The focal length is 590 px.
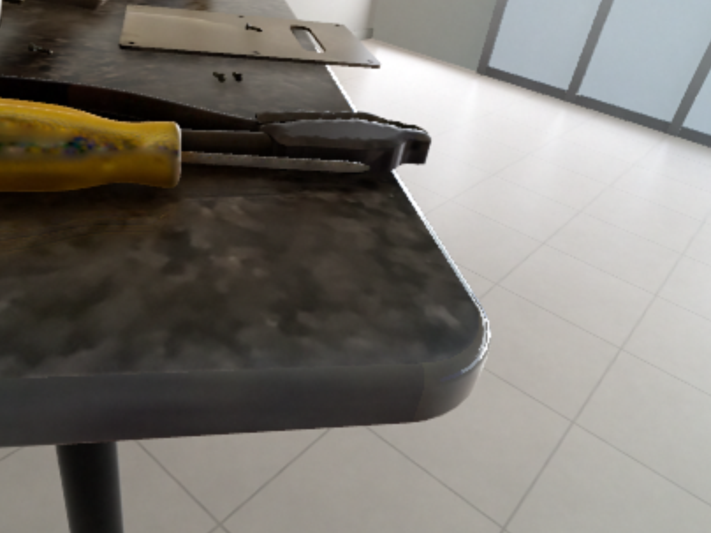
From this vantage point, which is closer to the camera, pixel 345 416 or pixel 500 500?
pixel 345 416

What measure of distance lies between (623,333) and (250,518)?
1029mm

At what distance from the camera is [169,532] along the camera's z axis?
0.867 meters

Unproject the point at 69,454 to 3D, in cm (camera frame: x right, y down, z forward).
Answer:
(-17.6, 11.5, 35.1)

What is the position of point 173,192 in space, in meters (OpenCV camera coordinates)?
(-0.056, -0.023, 0.177)

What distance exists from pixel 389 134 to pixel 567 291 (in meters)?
1.504

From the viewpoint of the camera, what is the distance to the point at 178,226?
0.163 metres

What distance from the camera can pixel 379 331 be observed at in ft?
0.462

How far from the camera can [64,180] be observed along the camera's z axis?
15.9 centimetres

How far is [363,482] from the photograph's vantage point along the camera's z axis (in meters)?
1.004

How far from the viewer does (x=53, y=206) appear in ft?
0.524

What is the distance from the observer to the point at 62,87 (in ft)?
0.686

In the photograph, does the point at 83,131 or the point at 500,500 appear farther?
the point at 500,500

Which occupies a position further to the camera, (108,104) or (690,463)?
(690,463)

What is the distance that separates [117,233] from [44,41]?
0.595ft

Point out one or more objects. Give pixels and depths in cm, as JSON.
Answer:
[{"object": "beige cover plate", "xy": [213, 32], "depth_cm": 32.6}]

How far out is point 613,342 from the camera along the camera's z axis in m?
1.460

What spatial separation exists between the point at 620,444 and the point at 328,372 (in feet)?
4.012
